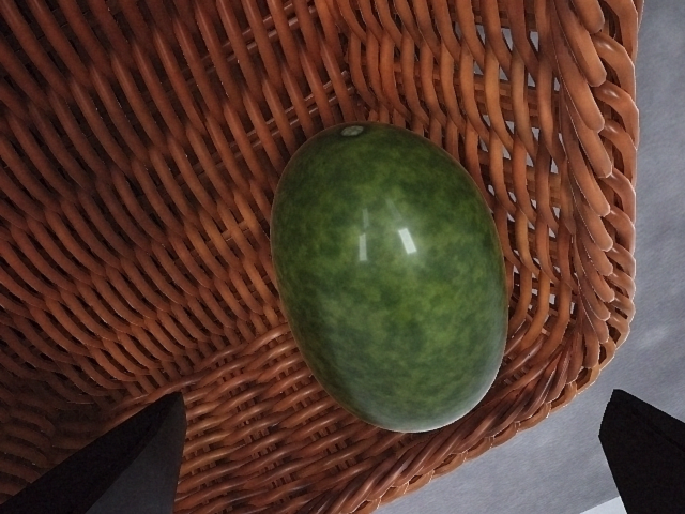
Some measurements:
The green fruit at 413,239 appears at a camera distance of 12.0 centimetres.
Between the surface at 542,367 and the surface at 516,53, the one that lies farther from the camera is the surface at 542,367.
The distance between the lens and the surface at 649,6 is 17.7 centimetres.
Between the surface at 333,148 and the surface at 249,163, the more distant from the lens is the surface at 249,163.
The scene depth at the surface at 530,88 is 12.0 centimetres.
The surface at 62,137 lies at roughly 13.5 centimetres from the camera.
The distance from the surface at 542,367 to the green fruit at 413,239 is 8.2 centimetres.
The distance separating the surface at 62,137 and the surface at 530,88 is roughly 10.2 centimetres.
